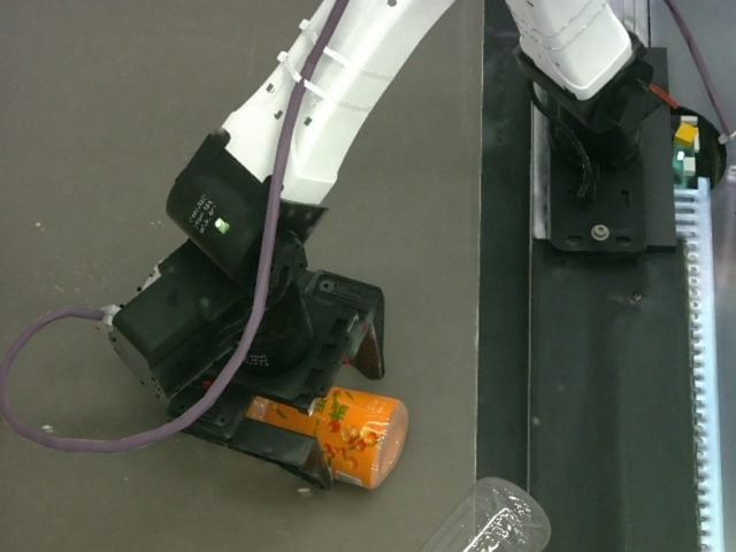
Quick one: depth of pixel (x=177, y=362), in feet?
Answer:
4.5 ft.
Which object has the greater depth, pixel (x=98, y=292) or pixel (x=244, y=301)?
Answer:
Pixel (x=98, y=292).
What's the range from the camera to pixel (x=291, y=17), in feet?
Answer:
5.7 ft.
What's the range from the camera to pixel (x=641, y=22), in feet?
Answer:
5.7 ft.
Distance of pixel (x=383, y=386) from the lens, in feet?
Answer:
5.2 ft.
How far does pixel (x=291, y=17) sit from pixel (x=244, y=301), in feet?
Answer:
1.4 ft.
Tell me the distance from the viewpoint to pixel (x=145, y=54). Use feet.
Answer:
5.7 ft.
